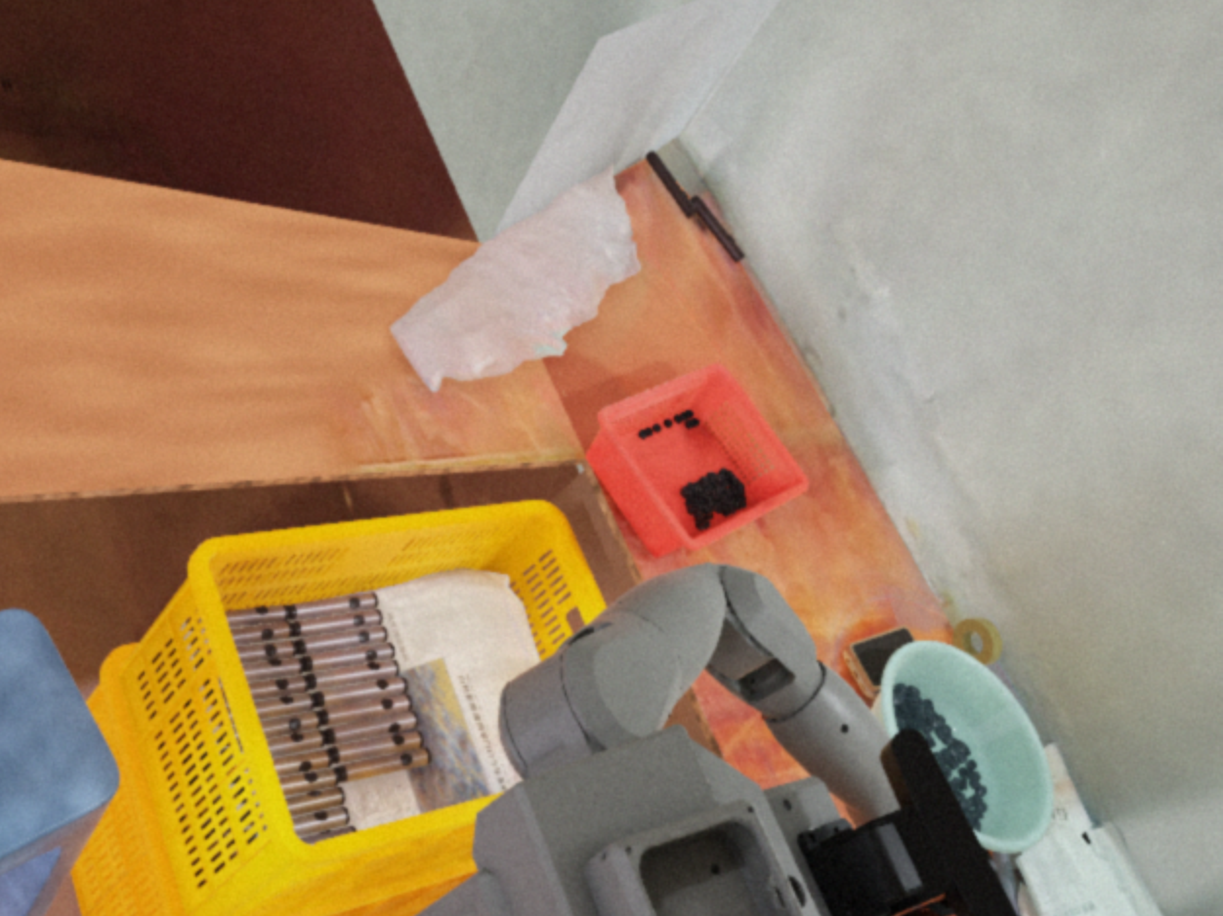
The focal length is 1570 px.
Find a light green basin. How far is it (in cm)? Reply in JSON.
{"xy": [1022, 762], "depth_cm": 229.4}
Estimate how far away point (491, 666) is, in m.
2.268
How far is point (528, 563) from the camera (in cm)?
233.1
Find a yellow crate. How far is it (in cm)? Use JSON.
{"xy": [241, 899], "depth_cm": 188.9}
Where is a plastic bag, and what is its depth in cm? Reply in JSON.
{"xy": [557, 284], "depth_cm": 245.1}
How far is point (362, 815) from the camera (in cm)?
201.7
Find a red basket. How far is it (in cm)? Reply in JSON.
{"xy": [618, 459], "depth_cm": 234.1}
